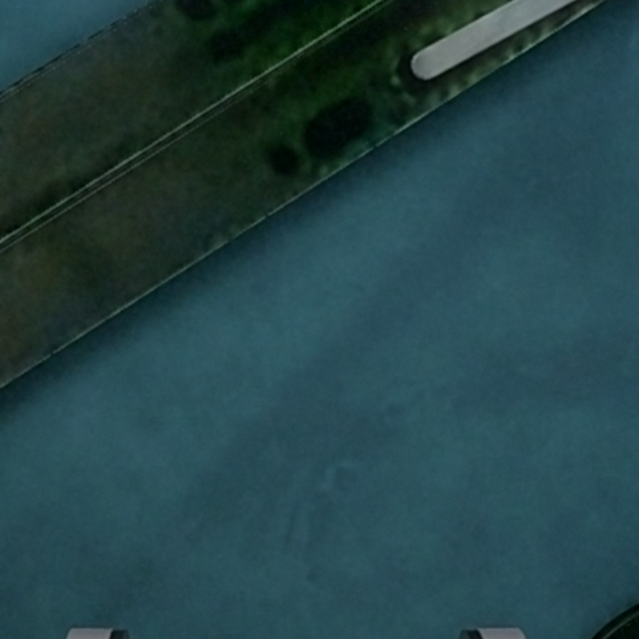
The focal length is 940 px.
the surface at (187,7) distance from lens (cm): 22.5
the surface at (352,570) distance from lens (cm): 26.4
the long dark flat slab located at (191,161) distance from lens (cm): 23.0
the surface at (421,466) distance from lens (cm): 26.2
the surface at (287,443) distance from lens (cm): 25.7
